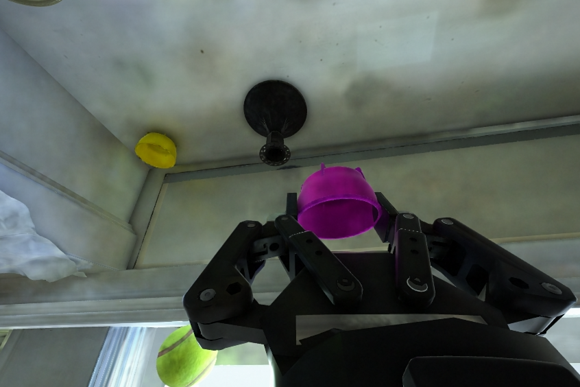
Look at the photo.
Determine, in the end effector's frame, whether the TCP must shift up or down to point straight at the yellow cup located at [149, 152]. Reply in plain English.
For pointing at the yellow cup located at [149, 152], the required vertical shift in the end effector's frame is down.
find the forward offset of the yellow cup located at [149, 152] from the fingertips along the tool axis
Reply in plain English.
The forward offset of the yellow cup located at [149, 152] from the gripper's fingertips along the tool axis is 0.235m.
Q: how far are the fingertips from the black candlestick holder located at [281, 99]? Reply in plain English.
Measured at the fingertips, my distance to the black candlestick holder is 0.209m.
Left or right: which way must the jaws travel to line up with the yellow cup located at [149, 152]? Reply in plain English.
With the gripper as reference, the yellow cup located at [149, 152] sits to the left.
